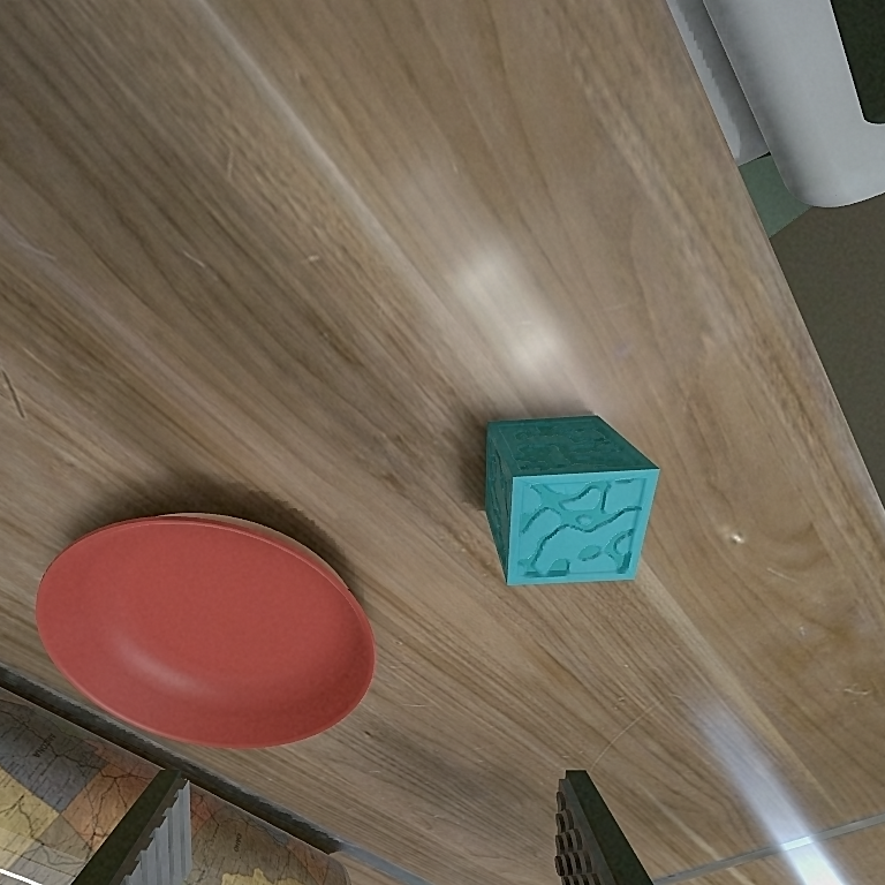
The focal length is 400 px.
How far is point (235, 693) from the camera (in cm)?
25.8
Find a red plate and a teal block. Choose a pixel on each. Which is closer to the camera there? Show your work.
Red plate: pixel (140, 641), depth ≈ 24.1 cm
Teal block: pixel (573, 467), depth ≈ 14.5 cm
Comparison: 14.5 < 24.1
Closer: teal block
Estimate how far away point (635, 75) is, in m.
0.132
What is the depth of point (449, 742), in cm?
29.4
